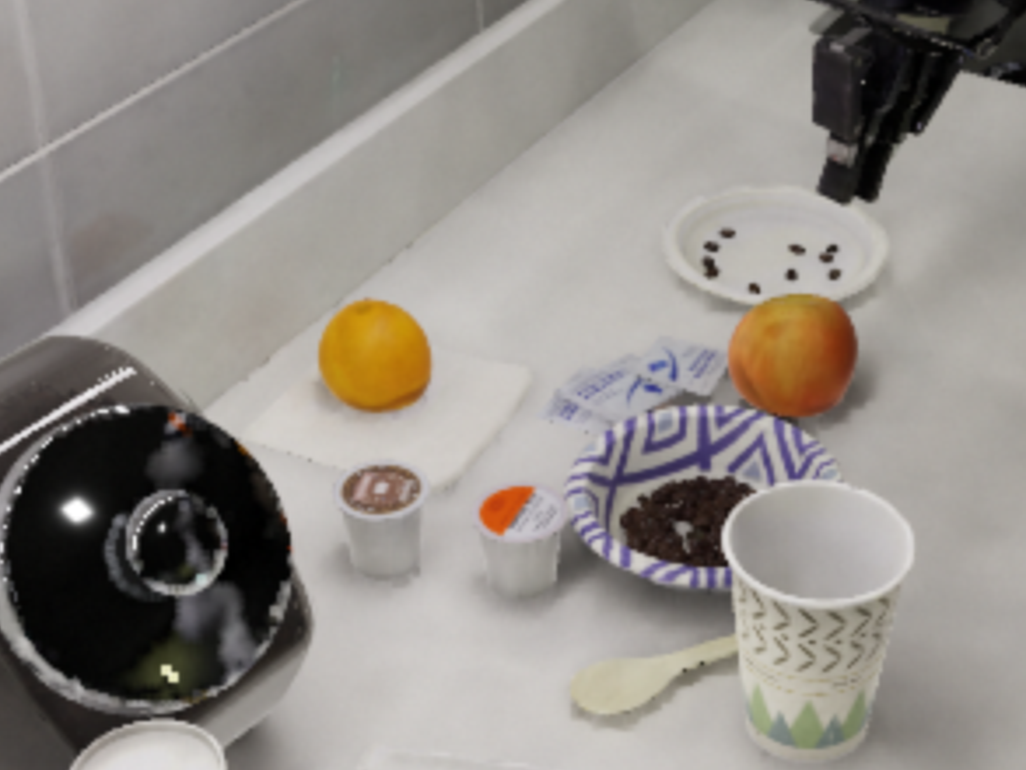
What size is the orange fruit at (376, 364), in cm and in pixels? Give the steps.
True size ≈ 6.5 cm
Edges: (376, 301), (376, 413)
Size in pixels = 413 - 301 = 112 px
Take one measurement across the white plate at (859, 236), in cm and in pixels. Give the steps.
True size ≈ 15.1 cm
Edges: (661, 245), (889, 245)
Size in pixels = 889 - 661 = 228 px
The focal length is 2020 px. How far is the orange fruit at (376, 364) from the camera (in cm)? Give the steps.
Depth = focal length * true size / size in pixels = 2020 * 6.5 / 112 = 117.2 cm
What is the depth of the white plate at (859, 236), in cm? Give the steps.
Depth = focal length * true size / size in pixels = 2020 * 15.1 / 228 = 133.8 cm
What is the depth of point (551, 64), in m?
1.451
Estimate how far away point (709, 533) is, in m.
1.092
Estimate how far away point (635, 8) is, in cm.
155.1
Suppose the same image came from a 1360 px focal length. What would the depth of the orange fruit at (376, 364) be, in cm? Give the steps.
Depth = focal length * true size / size in pixels = 1360 * 6.5 / 112 = 78.9 cm
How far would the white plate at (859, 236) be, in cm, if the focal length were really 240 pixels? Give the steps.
Depth = focal length * true size / size in pixels = 240 * 15.1 / 228 = 15.9 cm
